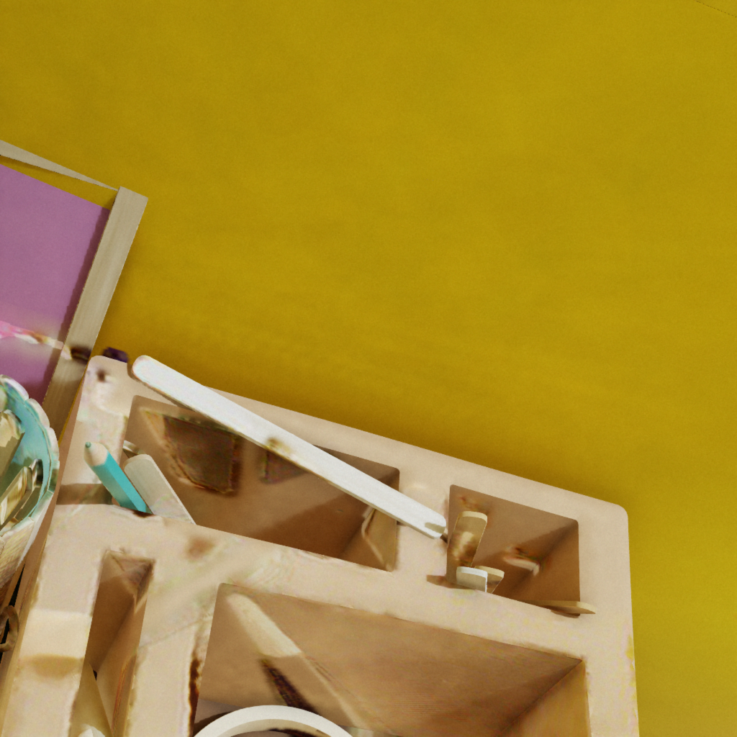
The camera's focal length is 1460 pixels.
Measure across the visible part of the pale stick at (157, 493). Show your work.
True size ≈ 1.1 cm
Edge pixels: (145, 502), (170, 485)
Apparent size = √((170 − 145)² + (502 − 485)²) = 30 px
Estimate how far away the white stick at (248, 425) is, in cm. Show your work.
True size ≈ 12.2 cm
Edge pixels: (133, 363), (443, 531)
Apparent size = √((443 − 133)² + (531 − 363)²) = 353 px
Depth = focal length × true size ÷ apparent size = 1460 × 12.2 ÷ 353 = 50.5 cm
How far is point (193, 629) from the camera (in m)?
0.46
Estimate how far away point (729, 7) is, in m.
0.39
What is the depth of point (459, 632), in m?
0.49
